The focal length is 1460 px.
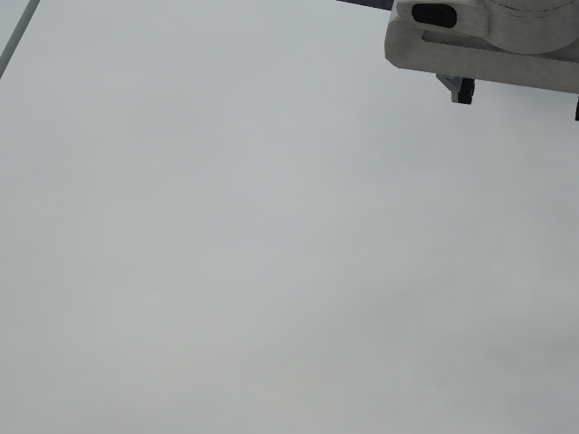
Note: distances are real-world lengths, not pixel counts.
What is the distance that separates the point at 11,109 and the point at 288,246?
13.55 inches

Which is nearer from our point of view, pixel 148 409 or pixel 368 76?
pixel 148 409

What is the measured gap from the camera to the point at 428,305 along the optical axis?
53.09 inches

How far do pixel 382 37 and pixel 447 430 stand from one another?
43.5 cm

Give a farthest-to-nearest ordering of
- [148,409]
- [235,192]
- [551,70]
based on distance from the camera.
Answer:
[235,192]
[148,409]
[551,70]

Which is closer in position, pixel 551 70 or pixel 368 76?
pixel 551 70

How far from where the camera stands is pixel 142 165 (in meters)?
1.47

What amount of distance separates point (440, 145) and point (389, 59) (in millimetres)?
395

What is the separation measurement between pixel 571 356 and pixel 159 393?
0.38 m

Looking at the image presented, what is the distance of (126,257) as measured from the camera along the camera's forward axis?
141.7 centimetres

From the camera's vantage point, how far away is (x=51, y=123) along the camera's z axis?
150.8 centimetres

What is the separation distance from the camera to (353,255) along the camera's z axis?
1.39 metres

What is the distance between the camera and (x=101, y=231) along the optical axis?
1.44 m

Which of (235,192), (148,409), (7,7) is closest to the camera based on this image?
(148,409)

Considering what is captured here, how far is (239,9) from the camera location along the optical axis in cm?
154.8

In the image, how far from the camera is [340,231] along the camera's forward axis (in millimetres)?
1400

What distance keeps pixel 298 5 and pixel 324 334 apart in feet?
1.26

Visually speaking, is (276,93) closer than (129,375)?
No

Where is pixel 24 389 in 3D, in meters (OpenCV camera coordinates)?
(-0.248, 0.161, 1.362)

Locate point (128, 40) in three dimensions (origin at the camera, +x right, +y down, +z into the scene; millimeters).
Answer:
(-171, -187, 1547)

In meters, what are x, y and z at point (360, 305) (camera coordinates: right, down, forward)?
(0.067, 0.083, 1.358)

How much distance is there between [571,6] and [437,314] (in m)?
0.48

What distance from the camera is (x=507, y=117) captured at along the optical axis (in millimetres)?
1437
